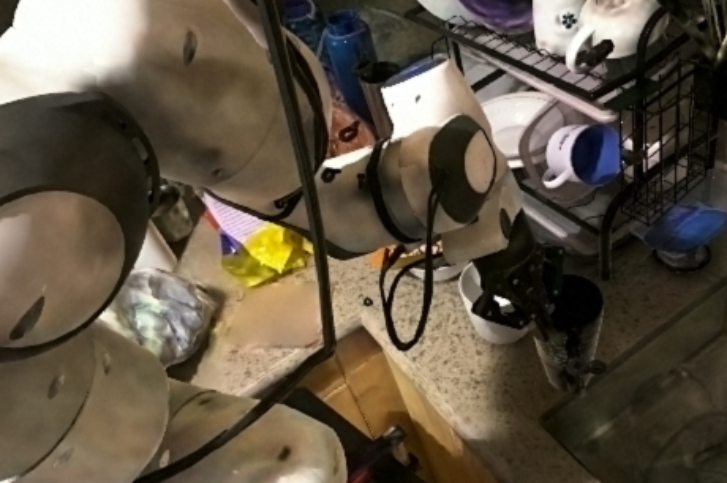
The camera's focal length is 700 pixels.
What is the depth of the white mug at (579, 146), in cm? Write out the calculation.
Physical size ≈ 9.1 cm
Opposite edges: (579, 124), (581, 182)
Size in the image = √((581 − 579)² + (182 − 124)²) = 58 px
Depth = focal length × physical size / size in the image = 700 × 9.1 / 58 = 109.8 cm
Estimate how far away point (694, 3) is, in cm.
96.1
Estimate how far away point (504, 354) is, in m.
1.03
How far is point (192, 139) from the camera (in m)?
0.36
